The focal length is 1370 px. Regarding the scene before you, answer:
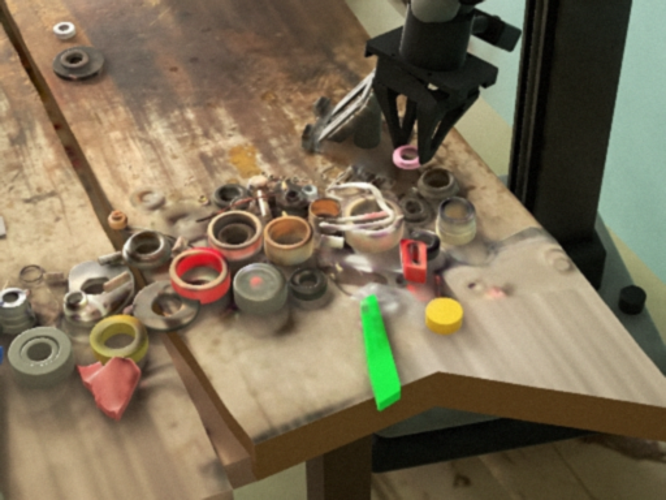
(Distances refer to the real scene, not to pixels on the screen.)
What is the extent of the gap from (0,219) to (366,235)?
341mm

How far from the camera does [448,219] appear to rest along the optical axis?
1230 millimetres

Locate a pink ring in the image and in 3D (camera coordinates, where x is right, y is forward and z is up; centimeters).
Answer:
(397, 152), at (5.8, 123.4, 8.7)

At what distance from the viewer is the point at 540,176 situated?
1.97 metres

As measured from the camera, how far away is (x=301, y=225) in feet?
4.08

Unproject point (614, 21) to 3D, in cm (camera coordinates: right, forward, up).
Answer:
(36.8, 179.8, 29.9)

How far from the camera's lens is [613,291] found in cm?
213.3

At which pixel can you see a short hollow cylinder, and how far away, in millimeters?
(288, 251), 1217 millimeters

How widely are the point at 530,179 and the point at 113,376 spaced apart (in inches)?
39.44

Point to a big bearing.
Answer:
[44, 343]

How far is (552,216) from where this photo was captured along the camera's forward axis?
203.4 cm

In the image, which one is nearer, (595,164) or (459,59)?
(459,59)

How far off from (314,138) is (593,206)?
80.4 cm

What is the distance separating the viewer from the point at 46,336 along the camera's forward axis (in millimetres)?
1151

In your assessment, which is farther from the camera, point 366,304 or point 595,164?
point 595,164

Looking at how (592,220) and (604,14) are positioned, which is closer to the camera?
(604,14)

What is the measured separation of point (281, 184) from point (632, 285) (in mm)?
956

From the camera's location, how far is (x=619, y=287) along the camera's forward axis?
7.016ft

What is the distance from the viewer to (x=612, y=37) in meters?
1.82

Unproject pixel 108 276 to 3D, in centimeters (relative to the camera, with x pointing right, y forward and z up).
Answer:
(-19.8, 121.2, -2.4)
